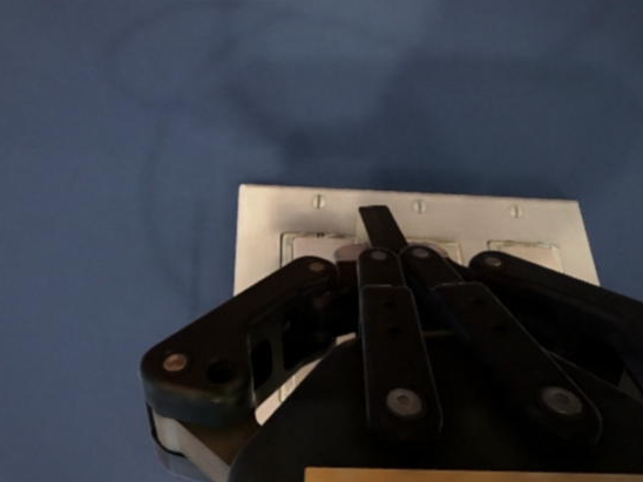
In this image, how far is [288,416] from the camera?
0.078m

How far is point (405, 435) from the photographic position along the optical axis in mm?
70

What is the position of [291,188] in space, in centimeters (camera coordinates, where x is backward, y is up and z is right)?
(-19.1, 2.3, -1.4)

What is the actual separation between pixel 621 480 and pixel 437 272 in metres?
0.058

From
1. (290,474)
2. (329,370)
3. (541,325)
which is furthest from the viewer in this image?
(541,325)

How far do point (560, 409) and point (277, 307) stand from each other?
5.8 cm

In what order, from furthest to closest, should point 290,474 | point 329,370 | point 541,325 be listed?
point 541,325, point 329,370, point 290,474

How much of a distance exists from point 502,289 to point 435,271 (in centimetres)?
1.7

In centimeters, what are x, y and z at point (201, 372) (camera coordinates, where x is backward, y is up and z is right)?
(-8.4, -2.6, -2.4)

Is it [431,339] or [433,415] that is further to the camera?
[431,339]

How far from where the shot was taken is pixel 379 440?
72 mm

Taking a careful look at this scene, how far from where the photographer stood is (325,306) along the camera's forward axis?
0.118 metres

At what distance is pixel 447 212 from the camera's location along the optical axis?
0.201 metres

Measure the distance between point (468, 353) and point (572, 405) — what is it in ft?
0.068

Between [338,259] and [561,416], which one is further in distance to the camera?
[338,259]

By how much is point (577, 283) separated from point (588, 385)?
0.113 ft

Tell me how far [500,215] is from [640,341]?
115 mm

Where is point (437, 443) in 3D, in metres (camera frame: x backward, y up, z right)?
(-0.073, -0.033, 0.018)

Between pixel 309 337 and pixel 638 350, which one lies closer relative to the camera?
pixel 638 350

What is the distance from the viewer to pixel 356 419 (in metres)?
0.078

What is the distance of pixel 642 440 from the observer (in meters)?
0.076

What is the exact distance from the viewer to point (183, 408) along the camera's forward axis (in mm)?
82

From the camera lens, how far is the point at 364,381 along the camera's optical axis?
8.6 centimetres
